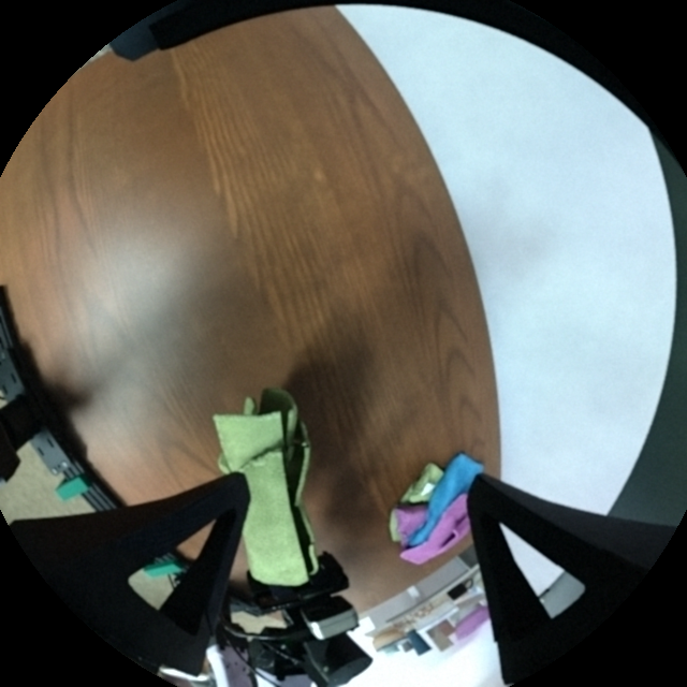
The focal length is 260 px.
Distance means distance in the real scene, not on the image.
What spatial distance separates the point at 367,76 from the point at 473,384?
23.93 inches

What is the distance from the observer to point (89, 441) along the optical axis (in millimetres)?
243

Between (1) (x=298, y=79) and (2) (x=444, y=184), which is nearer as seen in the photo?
(1) (x=298, y=79)

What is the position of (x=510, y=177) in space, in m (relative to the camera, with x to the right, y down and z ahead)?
(0.230, -0.229, 0.260)

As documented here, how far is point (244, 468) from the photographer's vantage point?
14.9 cm

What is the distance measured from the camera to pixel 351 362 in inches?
14.42

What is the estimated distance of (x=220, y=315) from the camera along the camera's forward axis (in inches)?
11.58

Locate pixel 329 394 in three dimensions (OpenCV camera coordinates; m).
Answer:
(-0.020, 0.071, 0.363)

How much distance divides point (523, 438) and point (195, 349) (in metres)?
0.66

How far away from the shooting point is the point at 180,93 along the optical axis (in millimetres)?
199

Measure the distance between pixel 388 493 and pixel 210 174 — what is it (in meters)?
0.59

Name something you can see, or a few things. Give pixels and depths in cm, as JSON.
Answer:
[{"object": "purple cloth", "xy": [442, 534], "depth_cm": 43.4}, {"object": "blue cloth", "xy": [457, 468], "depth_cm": 47.6}, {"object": "folded green cloth", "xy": [284, 539], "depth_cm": 14.4}]

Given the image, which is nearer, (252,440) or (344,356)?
(252,440)

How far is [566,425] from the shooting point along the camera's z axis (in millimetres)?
345

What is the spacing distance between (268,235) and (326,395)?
22.7 cm

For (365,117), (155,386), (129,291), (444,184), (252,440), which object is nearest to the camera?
(252,440)

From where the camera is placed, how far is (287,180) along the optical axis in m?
0.29

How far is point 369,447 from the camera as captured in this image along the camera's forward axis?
0.41 m
